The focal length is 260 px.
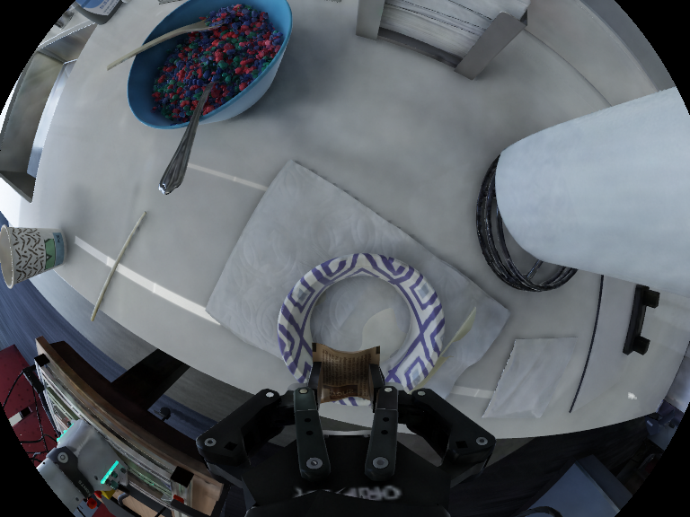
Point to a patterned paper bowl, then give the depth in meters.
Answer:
(309, 293), 0.215 meters

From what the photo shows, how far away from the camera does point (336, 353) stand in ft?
0.55

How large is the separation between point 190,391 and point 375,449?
1645mm

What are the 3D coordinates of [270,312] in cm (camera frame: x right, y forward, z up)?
(-7.3, 24.2, -5.3)

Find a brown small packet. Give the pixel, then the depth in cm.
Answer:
(340, 364), 17.0 cm

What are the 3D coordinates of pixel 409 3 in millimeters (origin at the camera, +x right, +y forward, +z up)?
(58, 145, 231)

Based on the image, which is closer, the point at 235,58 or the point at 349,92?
the point at 235,58

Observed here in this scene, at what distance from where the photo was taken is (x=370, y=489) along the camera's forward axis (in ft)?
0.22

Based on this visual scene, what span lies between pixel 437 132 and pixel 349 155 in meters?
0.09

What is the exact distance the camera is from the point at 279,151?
225 millimetres

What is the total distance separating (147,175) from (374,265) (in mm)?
270

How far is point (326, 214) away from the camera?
0.23m

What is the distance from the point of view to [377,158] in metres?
0.23

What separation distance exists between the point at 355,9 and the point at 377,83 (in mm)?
117

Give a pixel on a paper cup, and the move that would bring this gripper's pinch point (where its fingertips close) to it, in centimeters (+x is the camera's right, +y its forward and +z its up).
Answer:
[57,253], offset (-43.6, 3.5, 9.1)

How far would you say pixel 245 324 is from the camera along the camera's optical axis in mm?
243

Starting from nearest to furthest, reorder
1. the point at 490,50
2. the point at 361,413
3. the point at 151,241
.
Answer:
1. the point at 490,50
2. the point at 151,241
3. the point at 361,413

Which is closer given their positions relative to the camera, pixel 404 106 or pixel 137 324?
pixel 404 106

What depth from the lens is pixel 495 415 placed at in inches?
10.63

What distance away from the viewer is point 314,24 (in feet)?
0.67
